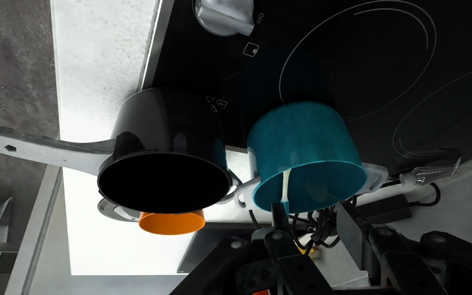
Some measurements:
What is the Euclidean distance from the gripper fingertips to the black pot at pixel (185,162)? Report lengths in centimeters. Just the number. 19.0
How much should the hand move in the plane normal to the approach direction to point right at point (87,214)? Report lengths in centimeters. left by 30.8, down by 13.0
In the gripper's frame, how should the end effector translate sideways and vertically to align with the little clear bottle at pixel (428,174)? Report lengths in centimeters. right by 22.8, down by 4.6
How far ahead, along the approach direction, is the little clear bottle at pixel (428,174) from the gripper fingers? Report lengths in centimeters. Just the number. 24.7
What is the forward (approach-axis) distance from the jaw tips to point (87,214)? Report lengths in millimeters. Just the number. 266
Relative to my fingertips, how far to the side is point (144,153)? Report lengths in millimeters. left by 113
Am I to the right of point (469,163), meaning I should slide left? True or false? false
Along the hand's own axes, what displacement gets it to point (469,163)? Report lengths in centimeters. right by 31.7, down by 3.9, forward by 28.9
